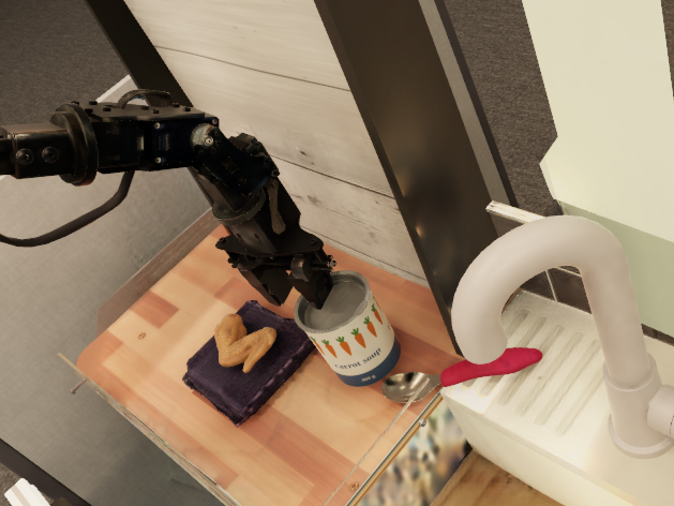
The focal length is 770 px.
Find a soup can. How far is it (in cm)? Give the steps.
Location: (350, 354)
Edge pixels: (329, 365), (390, 324)
Size in pixels = sqrt((390 - 329)**2 + (365 - 324)**2) = 73 px
True size ~ 6.1 cm
Depth = focal length * true size / size in pixels = 770 * 6.1 / 73 = 64.3 cm
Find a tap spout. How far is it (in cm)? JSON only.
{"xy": [480, 287], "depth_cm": 39.2}
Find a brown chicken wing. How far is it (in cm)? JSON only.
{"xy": [236, 348], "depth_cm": 68.4}
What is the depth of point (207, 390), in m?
0.693
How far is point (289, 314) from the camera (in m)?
0.742
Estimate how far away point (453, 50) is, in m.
1.195
